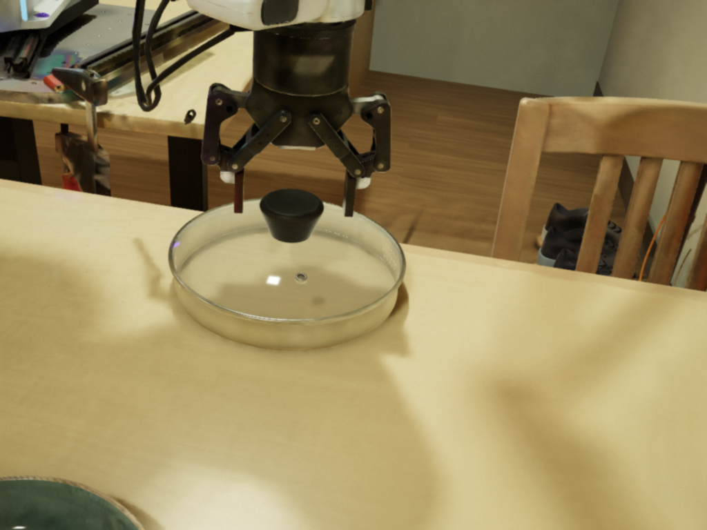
1. Does the glass lid fit in 0.2 m of space side to side? (Y/N)
Y
2. Quick one: depth of the glass lid in m? Number only.
0.625
3. If you measured the glass lid with a tape, what would you get along its longest side in m? Number only.
0.201
